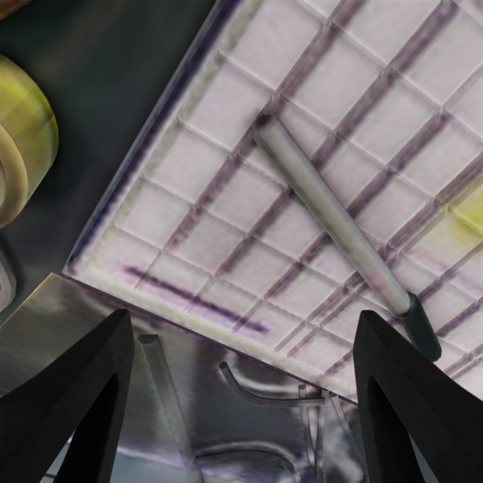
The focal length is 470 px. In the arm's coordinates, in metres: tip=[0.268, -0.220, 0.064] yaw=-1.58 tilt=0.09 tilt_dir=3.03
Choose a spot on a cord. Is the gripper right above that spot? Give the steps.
Cord: at (196, 460)
Spot straight below the gripper: (247, 229)
Error right in the picture ≈ -0.025 m
Error up in the picture ≈ -0.183 m
Picture right, in the arm's axes = (cos(yaw), sin(yaw)) = (cos(-1.58), sin(-1.58)) = (-0.009, -1.000)
Picture up, in the arm's axes = (-sin(yaw), cos(yaw)) = (1.000, -0.009)
Move = error right × picture right + error up × picture up = -0.025 × (-0.009, -1.000) + (-0.183) × (1.000, -0.009) = (-0.183, 0.027) m
Goal = tip + move = (0.268, -0.220) + (-0.183, 0.027) = (0.085, -0.193) m
Distance to move = √((-0.183)² + 0.027²) = 0.185 m
Lined up (within 0.02 m)? 0.185 ≥ 0.02, so no
